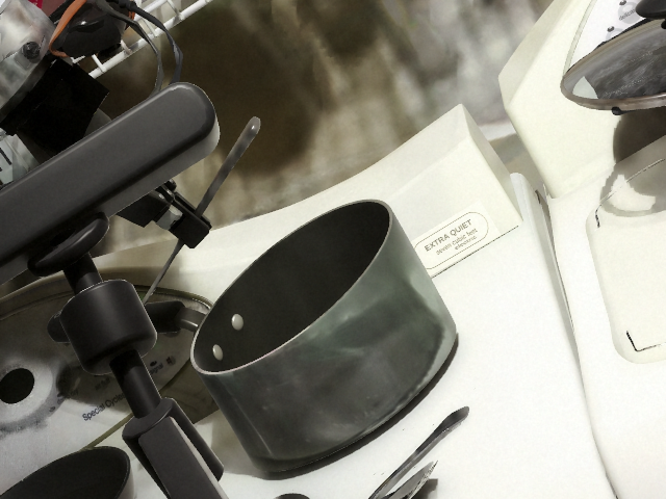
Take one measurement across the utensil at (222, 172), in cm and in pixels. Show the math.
True size: about 9.0 cm
Edges: (194, 215), (259, 118)
Apparent size = sqrt((259 - 194)^2 + (215 - 118)^2) = 117 px
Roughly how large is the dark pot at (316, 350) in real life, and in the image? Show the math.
True size: about 18.3 cm
Edges: (210, 393), (431, 280)
Apparent size = sqrt((431 - 210)^2 + (393 - 280)^2) = 248 px
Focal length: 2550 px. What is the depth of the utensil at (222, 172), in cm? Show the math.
Depth = focal length * true size / apparent size = 2550 * 9.0 / 117 = 196.2 cm
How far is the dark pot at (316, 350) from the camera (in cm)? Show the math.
Depth = focal length * true size / apparent size = 2550 * 18.3 / 248 = 188.2 cm
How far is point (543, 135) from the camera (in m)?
2.024
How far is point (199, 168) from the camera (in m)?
2.393
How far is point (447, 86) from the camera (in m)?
2.378
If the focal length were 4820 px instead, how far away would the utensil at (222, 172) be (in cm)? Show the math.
Depth = focal length * true size / apparent size = 4820 * 9.0 / 117 = 370.8 cm
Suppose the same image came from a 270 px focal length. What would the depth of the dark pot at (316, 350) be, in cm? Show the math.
Depth = focal length * true size / apparent size = 270 * 18.3 / 248 = 19.9 cm
